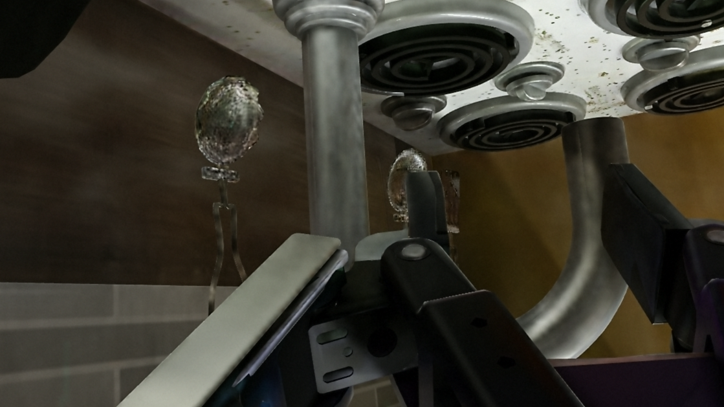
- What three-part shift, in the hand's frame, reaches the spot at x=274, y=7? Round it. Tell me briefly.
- That's 7cm left, 3cm up and 8cm forward.
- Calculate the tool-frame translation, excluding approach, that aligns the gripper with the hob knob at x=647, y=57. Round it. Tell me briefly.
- Shift 15cm right and 4cm down.
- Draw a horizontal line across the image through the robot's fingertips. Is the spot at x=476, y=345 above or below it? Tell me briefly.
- The spot at x=476, y=345 appears below the robot's fingertips in the image.
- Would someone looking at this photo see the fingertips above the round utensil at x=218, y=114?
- No.
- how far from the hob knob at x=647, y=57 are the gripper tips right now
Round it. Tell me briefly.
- roughly 35cm
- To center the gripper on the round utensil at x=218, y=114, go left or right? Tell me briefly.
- left
